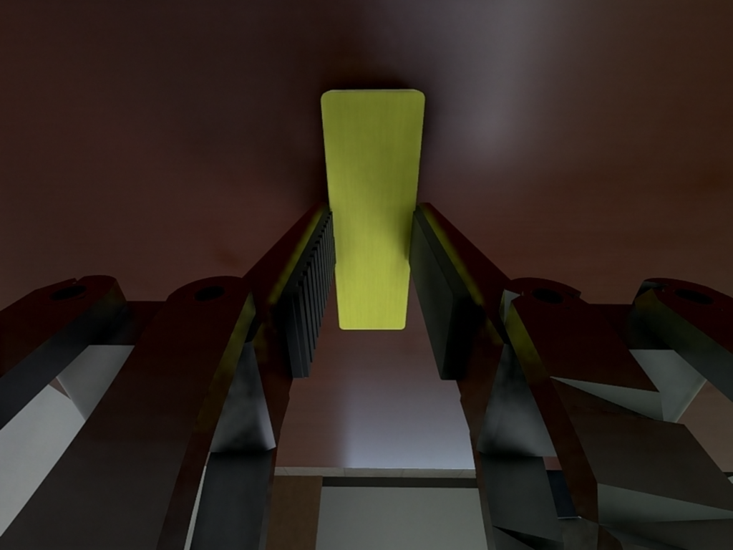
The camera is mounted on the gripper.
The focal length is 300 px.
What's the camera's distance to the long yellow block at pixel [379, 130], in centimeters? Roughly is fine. 8 cm
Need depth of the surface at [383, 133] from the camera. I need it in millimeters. 85 mm
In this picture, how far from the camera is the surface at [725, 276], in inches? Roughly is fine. 6 in
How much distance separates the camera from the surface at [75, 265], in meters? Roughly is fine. 0.15 m
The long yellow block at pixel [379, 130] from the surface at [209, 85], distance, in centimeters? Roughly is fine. 6 cm
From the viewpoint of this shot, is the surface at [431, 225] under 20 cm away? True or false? true
